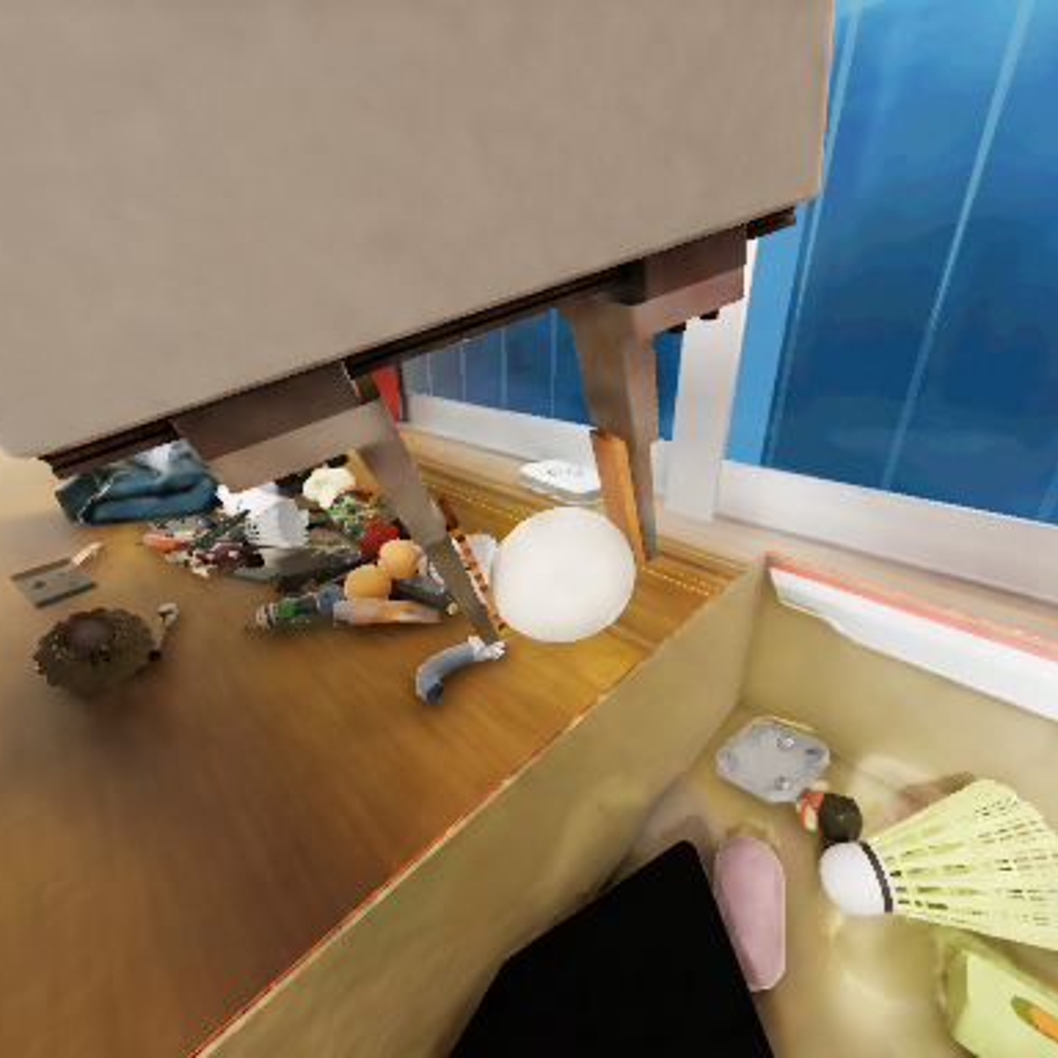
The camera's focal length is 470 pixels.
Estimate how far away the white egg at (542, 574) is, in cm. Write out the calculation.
Actual size ≈ 3.8 cm
Endpoints: (487, 574), (633, 574)
Size in the image = 633 - 487 = 146 px
Distance from the camera = focal length · actual size / size in the image = 470 · 3.8 / 146 = 12.2 cm
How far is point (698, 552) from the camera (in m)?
0.339
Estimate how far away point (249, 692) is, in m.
0.323
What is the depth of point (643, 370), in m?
0.100
